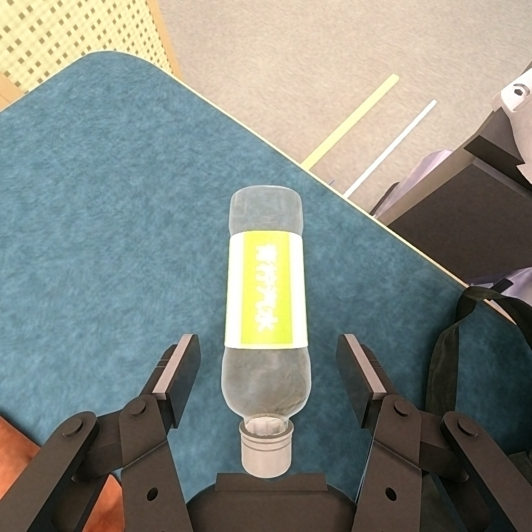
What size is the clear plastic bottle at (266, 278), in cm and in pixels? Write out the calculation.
True size: about 14.9 cm
Opposite edges: (266, 184), (266, 435)
Apparent size = 435 - 184 = 251 px
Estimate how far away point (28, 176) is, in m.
0.203
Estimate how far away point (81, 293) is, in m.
0.178
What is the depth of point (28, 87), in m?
0.459
